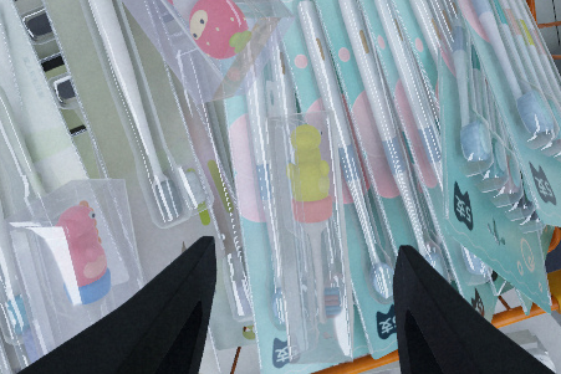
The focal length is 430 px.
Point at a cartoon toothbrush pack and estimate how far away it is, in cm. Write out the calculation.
Pixel: (305, 286)
Endpoints: (298, 113), (323, 362)
Apparent size = sqrt((323 - 298)**2 + (362 - 113)**2) = 250 px
Physical size ~ 12.1 cm
Depth = focal length * physical size / apparent size = 430 * 12.1 / 250 = 20.8 cm
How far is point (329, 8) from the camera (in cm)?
24.0
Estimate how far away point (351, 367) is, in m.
0.293
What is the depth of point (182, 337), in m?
0.092
